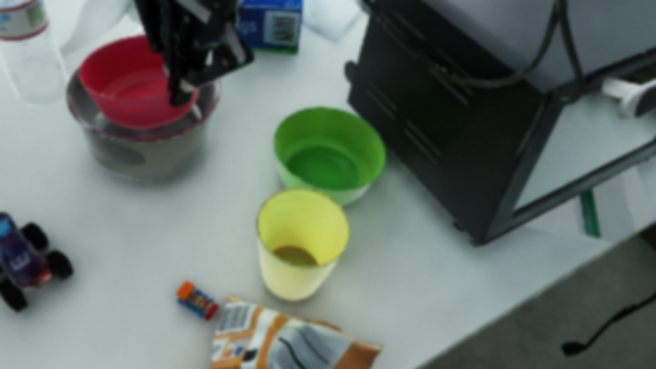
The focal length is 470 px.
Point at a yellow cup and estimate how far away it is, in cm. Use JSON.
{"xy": [314, 244], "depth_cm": 45.1}
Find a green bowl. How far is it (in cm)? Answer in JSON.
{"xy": [317, 146], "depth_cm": 56.1}
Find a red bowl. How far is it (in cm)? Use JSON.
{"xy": [129, 82], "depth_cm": 52.3}
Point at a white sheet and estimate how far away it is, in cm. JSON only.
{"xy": [319, 15], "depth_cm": 73.8}
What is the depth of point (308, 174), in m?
0.53
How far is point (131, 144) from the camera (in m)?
0.44
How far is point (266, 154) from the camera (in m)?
0.55
